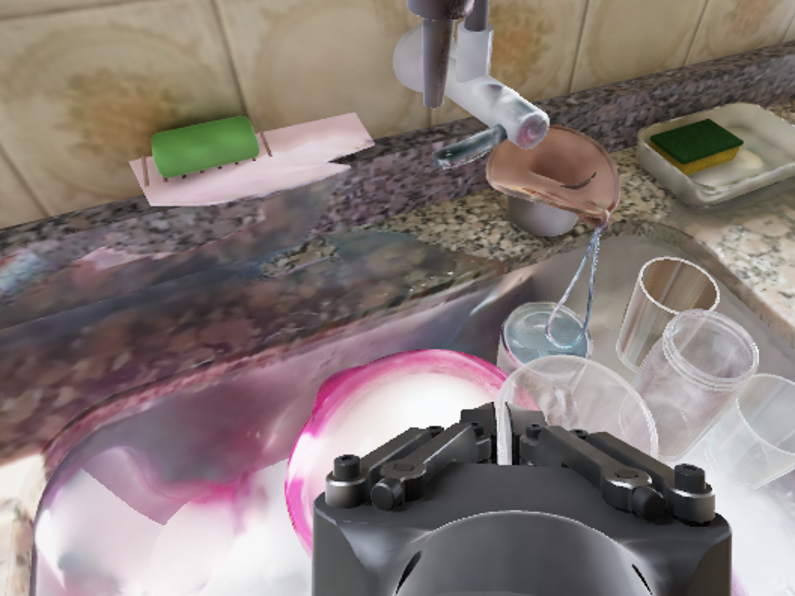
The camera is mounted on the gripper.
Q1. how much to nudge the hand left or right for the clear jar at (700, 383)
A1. The side offset from the fingertips to the clear jar at (700, 383) works out to 14.8 cm to the right.

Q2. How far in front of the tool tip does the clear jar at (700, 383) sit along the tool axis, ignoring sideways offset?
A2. Ignoring sideways offset, the clear jar at (700, 383) is ahead of the fingertips along the approach axis by 15.2 cm.

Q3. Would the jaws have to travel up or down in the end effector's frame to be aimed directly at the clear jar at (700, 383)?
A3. For pointing at the clear jar at (700, 383), the required vertical shift in the end effector's frame is down.

